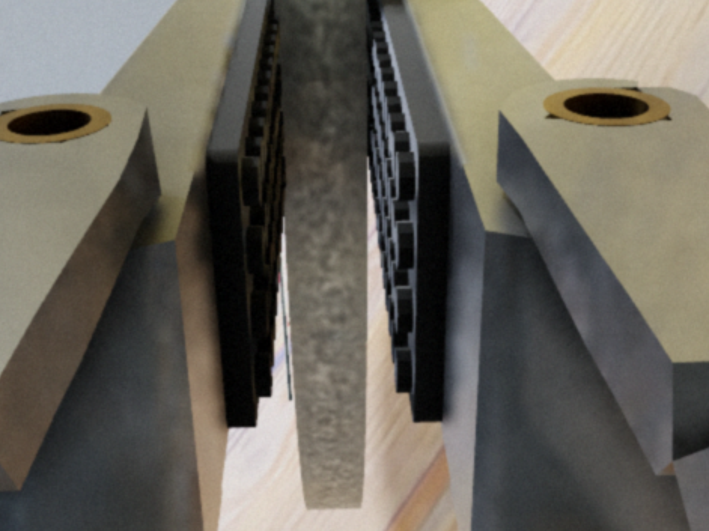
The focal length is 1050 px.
what is distance of the spot at (x=354, y=319) to the camera
Use inches. 5
The spot at (x=518, y=72) — depth? Use inches. 3
Relative to the camera, is the spot at (x=274, y=18) nearer than the spot at (x=449, y=354)? no
Please identify which of the spot at (x=334, y=379) and the spot at (x=235, y=29) is nearest the camera. spot at (x=235, y=29)
